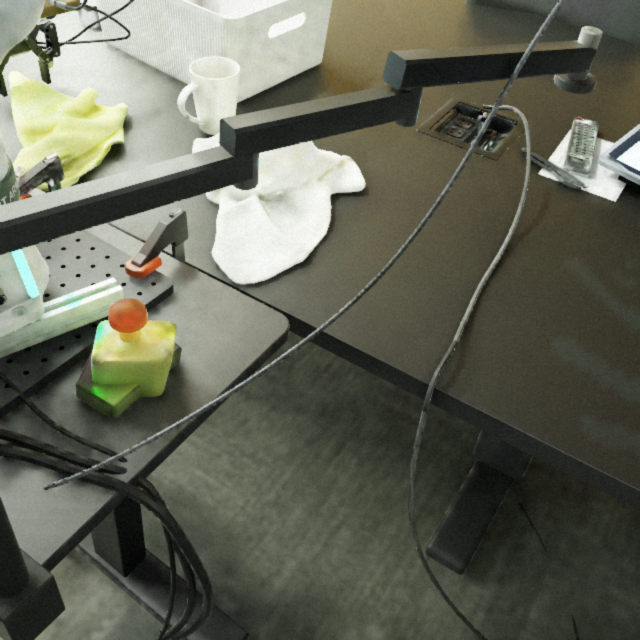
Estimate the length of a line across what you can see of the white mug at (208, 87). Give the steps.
True size ≈ 12.3 cm
Opposite edges: (204, 132), (211, 57)
Size in pixels = √((211 - 204)² + (132 - 57)²) = 75 px
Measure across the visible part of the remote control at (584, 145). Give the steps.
True size ≈ 4.4 cm
Opposite edges: (569, 142), (594, 148)
Size in pixels = √((594 - 569)² + (148 - 142)²) = 26 px
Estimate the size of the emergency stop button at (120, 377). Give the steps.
True size ≈ 10.4 cm
Opposite edges: (102, 412), (150, 321)
Size in pixels = √((150 - 102)² + (412 - 321)²) = 103 px
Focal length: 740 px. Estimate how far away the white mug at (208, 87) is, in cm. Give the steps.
Distance from the camera = focal length × true size / size in pixels = 740 × 12.3 / 75 = 121.4 cm
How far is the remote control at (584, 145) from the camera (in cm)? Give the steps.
Distance from the camera = focal length × true size / size in pixels = 740 × 4.4 / 26 = 125.2 cm
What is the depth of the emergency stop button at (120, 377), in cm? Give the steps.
Distance from the camera = focal length × true size / size in pixels = 740 × 10.4 / 103 = 74.7 cm
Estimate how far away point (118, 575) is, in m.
1.392
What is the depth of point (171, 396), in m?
0.781
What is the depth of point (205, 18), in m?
1.237
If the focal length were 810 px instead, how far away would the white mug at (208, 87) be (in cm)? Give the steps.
Distance from the camera = focal length × true size / size in pixels = 810 × 12.3 / 75 = 132.8 cm
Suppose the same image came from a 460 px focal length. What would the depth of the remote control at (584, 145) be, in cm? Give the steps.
Distance from the camera = focal length × true size / size in pixels = 460 × 4.4 / 26 = 77.8 cm
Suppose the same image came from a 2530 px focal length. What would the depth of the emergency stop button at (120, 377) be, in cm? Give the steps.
Distance from the camera = focal length × true size / size in pixels = 2530 × 10.4 / 103 = 255.5 cm
